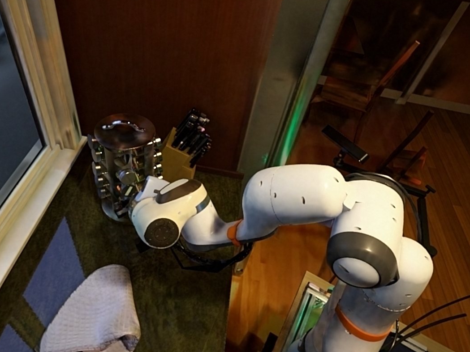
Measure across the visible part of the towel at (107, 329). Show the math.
Real span ≈ 22.6 cm
Edge pixels: (65, 300), (134, 348)
Apparent span = √((134 − 65)² + (348 − 300)²) = 84 px
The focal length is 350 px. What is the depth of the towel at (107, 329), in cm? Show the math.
Depth = focal length × real span / apparent span = 350 × 22.6 / 84 = 94.2 cm
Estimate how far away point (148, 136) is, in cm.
99.8
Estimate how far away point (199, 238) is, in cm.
78.7
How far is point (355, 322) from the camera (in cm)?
69.2
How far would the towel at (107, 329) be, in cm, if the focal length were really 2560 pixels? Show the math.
Depth = focal length × real span / apparent span = 2560 × 22.6 / 84 = 688.8 cm
